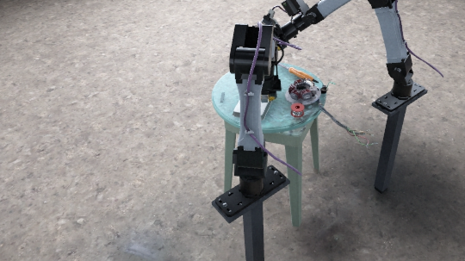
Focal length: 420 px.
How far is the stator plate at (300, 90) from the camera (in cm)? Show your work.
Actual size ≈ 10.4 cm
Opposite edges: (292, 83), (312, 103)
Apparent size = √((312 − 292)² + (103 − 83)²) = 28 px
Distance from the camera = focal length × actual size / apparent size = 420 × 10.4 / 28 = 156.0 cm
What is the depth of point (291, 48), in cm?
271.5
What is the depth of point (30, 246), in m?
1.576
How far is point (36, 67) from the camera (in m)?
2.599
